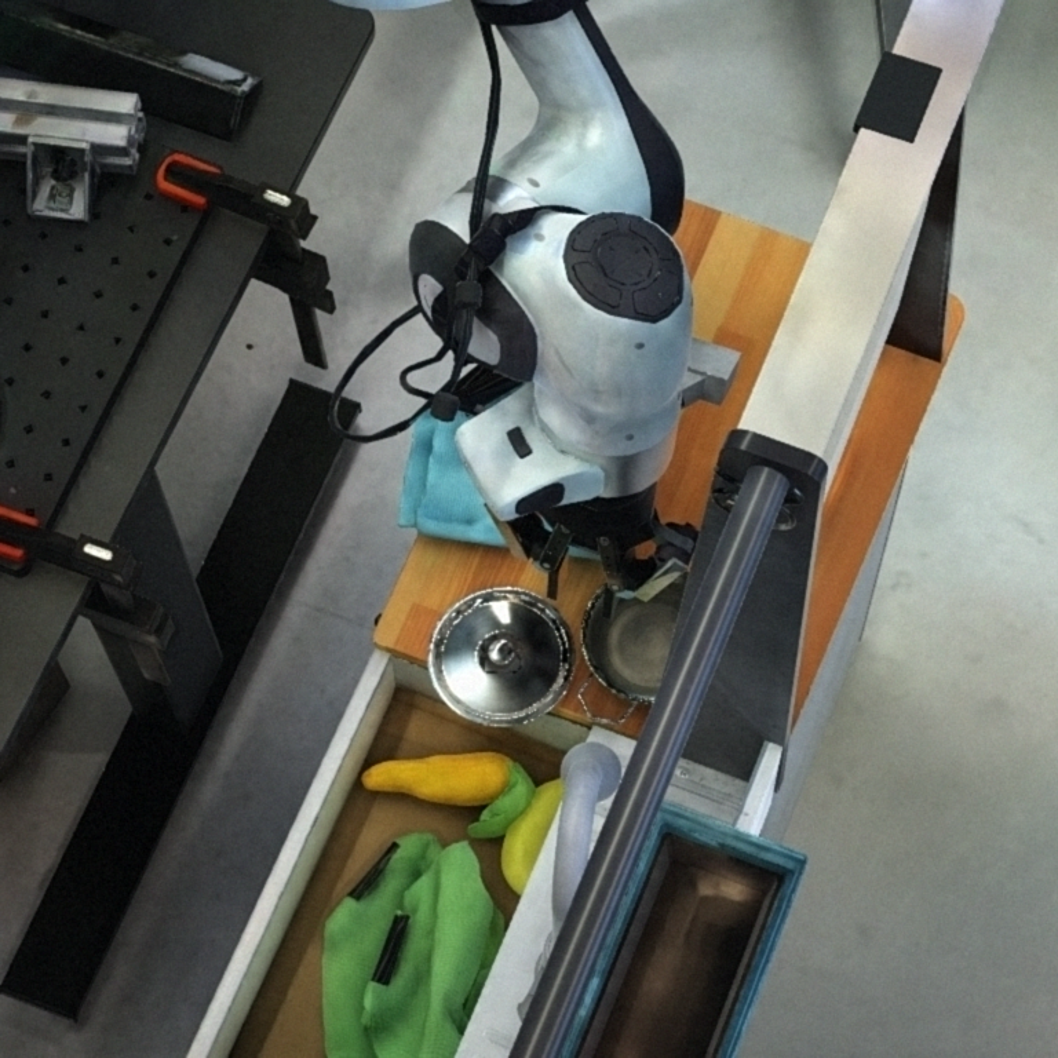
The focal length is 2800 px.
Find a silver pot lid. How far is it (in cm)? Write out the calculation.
Position in the image: (504, 631)
Endpoints: (450, 708), (552, 606)
Size in the image = sqrt((552 - 450)^2 + (708 - 606)^2) = 144 px
Real size ≈ 9.8 cm
Depth = focal length * real size / size in the image = 2800 * 9.8 / 144 = 190.6 cm
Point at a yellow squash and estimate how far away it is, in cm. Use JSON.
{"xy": [511, 796], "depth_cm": 189.3}
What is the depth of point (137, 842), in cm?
236.1
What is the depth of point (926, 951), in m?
2.398
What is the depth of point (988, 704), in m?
2.487
